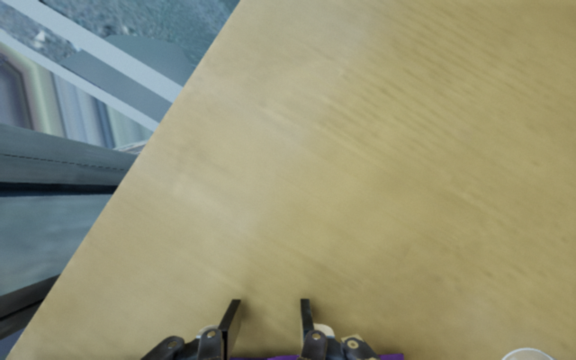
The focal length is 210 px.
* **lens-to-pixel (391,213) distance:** 17.1 cm
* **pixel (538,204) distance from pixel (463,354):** 13.8 cm
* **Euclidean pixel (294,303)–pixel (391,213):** 10.8 cm
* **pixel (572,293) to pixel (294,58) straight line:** 30.2 cm
